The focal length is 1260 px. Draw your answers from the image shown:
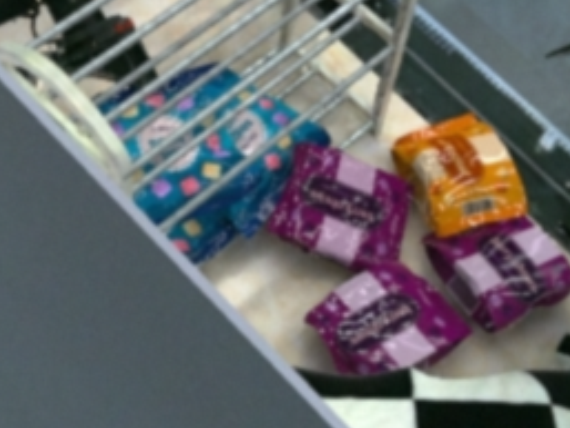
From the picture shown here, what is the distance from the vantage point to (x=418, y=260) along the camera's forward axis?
1.60m

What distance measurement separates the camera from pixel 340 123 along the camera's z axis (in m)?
1.70

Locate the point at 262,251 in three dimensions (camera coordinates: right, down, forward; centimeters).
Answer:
(-2.8, 4.8, 158.6)

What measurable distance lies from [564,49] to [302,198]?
1.563ft

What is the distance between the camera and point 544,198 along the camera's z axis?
1.67 metres

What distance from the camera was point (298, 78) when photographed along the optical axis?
66.73 inches

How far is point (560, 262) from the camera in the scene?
1.55 m

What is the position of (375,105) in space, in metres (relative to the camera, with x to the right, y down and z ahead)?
(0.119, -0.142, 1.645)

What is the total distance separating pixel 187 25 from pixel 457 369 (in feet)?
2.02

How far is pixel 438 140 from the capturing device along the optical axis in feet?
5.38

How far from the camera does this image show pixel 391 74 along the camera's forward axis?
1.57 meters

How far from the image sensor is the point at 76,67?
1510 millimetres
